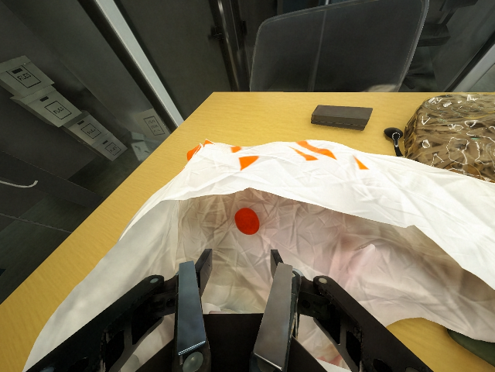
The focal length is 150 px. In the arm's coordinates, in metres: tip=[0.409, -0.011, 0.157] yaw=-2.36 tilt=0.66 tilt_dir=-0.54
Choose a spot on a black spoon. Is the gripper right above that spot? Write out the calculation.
Black spoon: pixel (392, 133)
Spot straight below the gripper: (255, 267)
Error right in the picture ~ 0.312 m
Error up in the picture ~ 0.253 m
Picture right, in the arm's axes = (cos(yaw), sin(yaw)) = (cos(-2.36), sin(-2.36)) = (-0.710, -0.704)
Picture up, in the arm's axes = (-sin(yaw), cos(yaw)) = (0.704, -0.710)
Move = error right * picture right + error up * picture up = 0.312 * (-0.710, -0.704) + 0.253 * (0.704, -0.710) = (-0.043, -0.399) m
Target = tip + move = (0.409, -0.011) + (-0.043, -0.399) = (0.366, -0.410) m
Distance to move = sqrt((-0.043)**2 + (-0.399)**2) = 0.401 m
Lined up (within 0.02 m)? 0.401 >= 0.02, so no
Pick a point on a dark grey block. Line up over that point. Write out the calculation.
Dark grey block: pixel (357, 117)
Spot straight below the gripper: (255, 267)
Error right in the picture ~ 0.253 m
Error up in the picture ~ 0.302 m
Picture right, in the arm's axes = (cos(yaw), sin(yaw)) = (cos(-2.36), sin(-2.36)) = (-0.710, -0.704)
Picture up, in the arm's axes = (-sin(yaw), cos(yaw)) = (0.704, -0.710)
Move = error right * picture right + error up * picture up = 0.253 * (-0.710, -0.704) + 0.302 * (0.704, -0.710) = (0.033, -0.393) m
Target = tip + move = (0.409, -0.011) + (0.033, -0.393) = (0.442, -0.404) m
Distance to move = sqrt(0.033**2 + (-0.393)**2) = 0.394 m
Lined up before moving (within 0.02 m)? 0.394 >= 0.02, so no
